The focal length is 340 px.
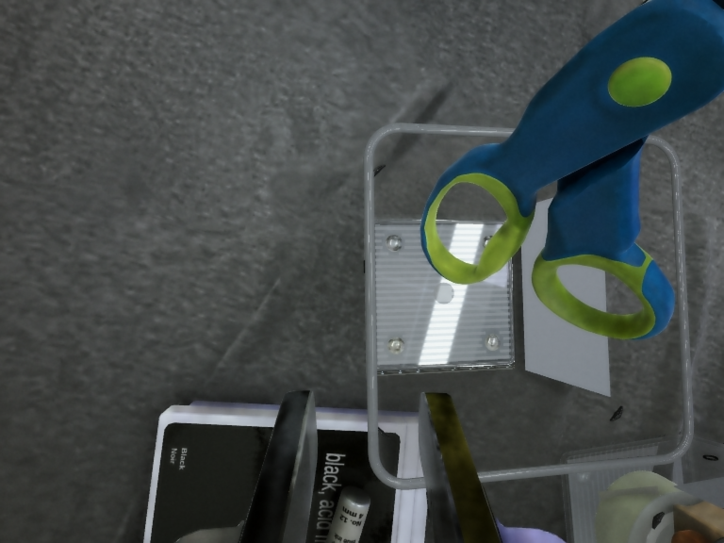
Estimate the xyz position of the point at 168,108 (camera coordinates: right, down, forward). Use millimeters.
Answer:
(-93, -78, 161)

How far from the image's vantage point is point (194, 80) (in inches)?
6.40

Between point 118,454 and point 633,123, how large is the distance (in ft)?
0.707

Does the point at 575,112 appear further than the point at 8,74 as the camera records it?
No

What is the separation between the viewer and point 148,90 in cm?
16.0

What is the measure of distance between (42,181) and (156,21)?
0.302 feet

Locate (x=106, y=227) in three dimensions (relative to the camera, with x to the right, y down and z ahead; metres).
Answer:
(-0.118, -0.020, 0.155)

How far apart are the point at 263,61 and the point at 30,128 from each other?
110 millimetres

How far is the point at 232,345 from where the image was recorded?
6.29 inches

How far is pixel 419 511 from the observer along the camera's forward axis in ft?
0.509

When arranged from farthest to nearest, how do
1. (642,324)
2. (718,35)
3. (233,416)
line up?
(233,416)
(642,324)
(718,35)

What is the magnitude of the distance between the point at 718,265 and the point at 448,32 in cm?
20.6

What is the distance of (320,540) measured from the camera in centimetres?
14.5

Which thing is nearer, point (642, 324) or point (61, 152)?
point (642, 324)

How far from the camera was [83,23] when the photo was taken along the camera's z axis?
0.157 metres

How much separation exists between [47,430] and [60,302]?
0.057 meters

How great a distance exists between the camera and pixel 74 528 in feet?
0.487

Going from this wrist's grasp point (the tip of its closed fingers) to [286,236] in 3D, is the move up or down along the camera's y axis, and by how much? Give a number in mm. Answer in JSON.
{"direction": "up", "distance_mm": 55}

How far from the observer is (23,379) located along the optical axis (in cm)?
14.8

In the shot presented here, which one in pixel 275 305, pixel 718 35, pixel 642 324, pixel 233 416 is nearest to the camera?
pixel 718 35

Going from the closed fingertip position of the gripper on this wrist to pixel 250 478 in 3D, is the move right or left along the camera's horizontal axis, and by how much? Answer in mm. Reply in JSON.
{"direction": "left", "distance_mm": 49}

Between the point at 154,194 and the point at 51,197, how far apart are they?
4.3cm

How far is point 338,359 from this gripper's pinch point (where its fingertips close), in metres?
0.087

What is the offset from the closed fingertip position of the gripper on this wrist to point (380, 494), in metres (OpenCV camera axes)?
(0.007, 0.062, 0.068)

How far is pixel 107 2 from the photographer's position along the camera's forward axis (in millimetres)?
159

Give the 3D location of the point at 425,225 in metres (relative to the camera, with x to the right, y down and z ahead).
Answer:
(0.027, -0.019, 0.140)
